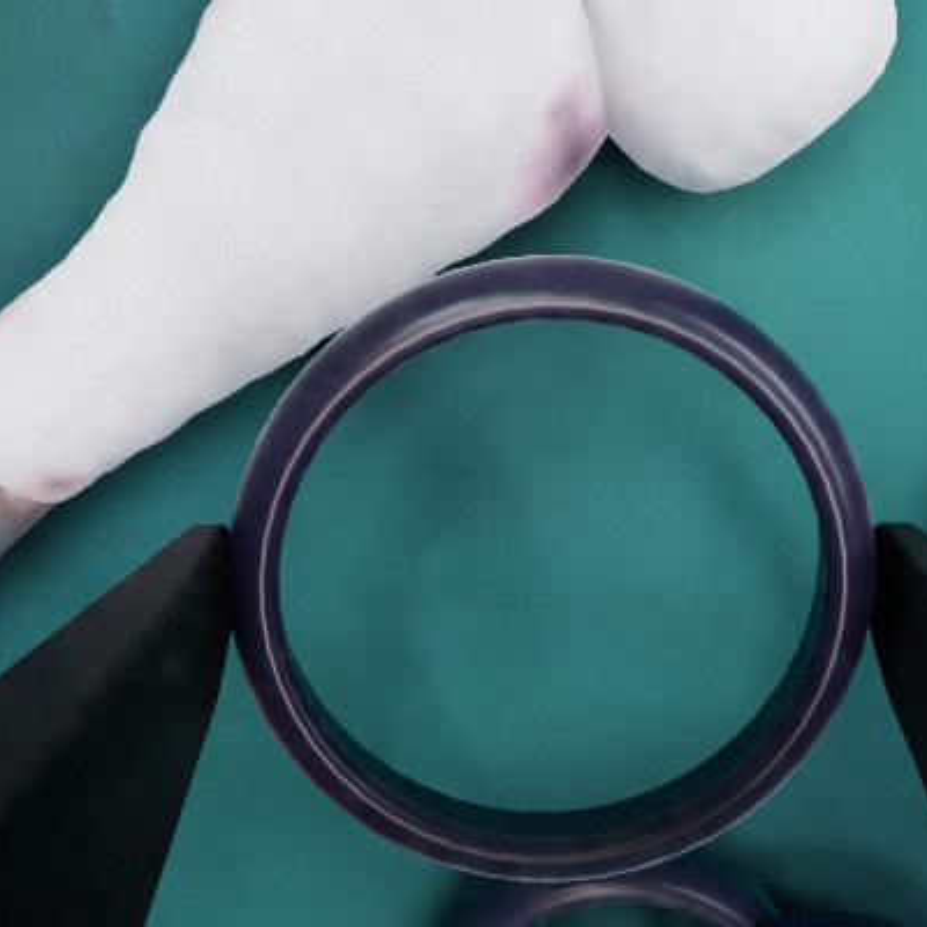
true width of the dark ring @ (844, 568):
0.076 meters
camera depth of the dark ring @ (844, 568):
0.099 meters
